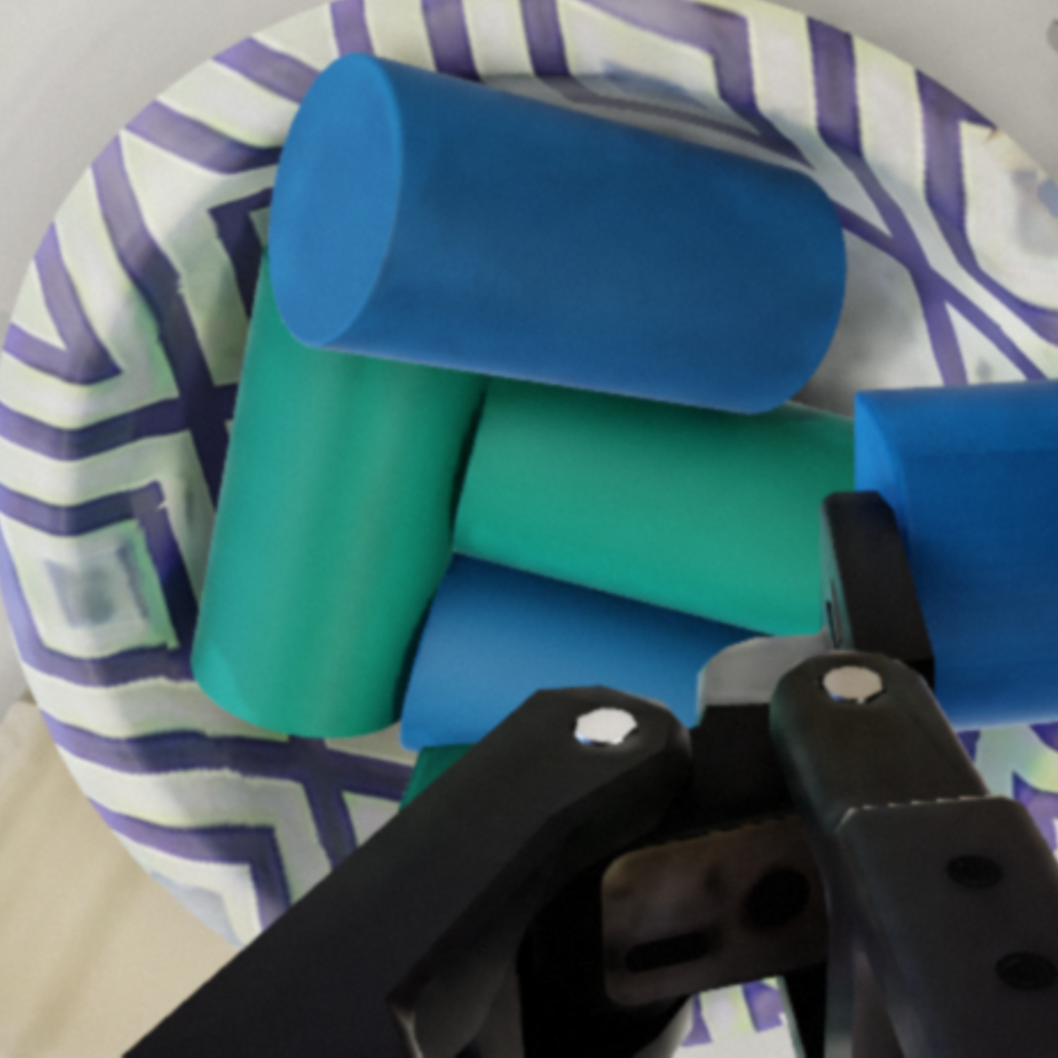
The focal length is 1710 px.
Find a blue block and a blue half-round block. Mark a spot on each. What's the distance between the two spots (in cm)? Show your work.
Blue block: at (534, 195), depth ≈ 17.5 cm
Blue half-round block: at (1011, 491), depth ≈ 16.3 cm
Gap in the image plane ≈ 5.6 cm
Depth gap = 17.5 − 16.3 = 1.2 cm
Straight-line distance = √(gap in the image plane² + depth gap²) = √(5.6² + 1.2²) = 5.7 cm
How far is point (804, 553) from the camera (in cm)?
21.5
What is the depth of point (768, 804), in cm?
12.2
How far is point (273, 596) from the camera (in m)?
0.213
